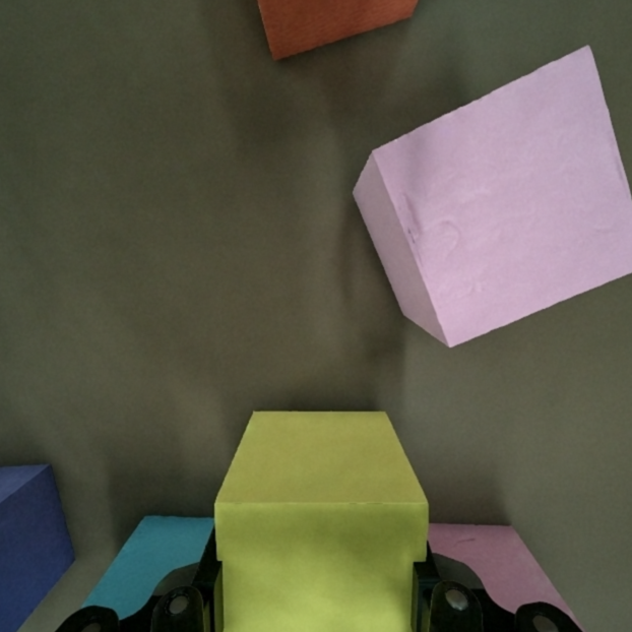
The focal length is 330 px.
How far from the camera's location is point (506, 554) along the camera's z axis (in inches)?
6.19

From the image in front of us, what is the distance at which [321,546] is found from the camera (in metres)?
0.097

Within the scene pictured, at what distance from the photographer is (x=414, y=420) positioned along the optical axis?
16.6cm

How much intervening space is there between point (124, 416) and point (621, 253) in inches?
8.33

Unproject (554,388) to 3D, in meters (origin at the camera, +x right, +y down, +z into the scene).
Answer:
(0.117, 0.036, 0.161)

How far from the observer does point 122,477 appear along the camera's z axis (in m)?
0.176

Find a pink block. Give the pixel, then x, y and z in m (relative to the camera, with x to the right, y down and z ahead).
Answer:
(449, 213), at (0.037, -0.028, 0.091)

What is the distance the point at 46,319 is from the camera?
16.2 centimetres

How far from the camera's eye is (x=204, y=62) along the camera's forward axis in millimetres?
140

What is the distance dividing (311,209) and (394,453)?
10.7 cm

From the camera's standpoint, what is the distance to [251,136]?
0.474 feet

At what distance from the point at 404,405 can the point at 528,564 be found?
89mm

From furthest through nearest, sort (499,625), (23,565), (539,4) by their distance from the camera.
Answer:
(23,565) > (539,4) > (499,625)

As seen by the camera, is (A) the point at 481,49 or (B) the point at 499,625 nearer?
(B) the point at 499,625

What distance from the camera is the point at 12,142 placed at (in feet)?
0.485

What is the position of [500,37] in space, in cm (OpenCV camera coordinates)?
(7.6, -11.5, 13.5)

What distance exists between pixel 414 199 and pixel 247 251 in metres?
0.086
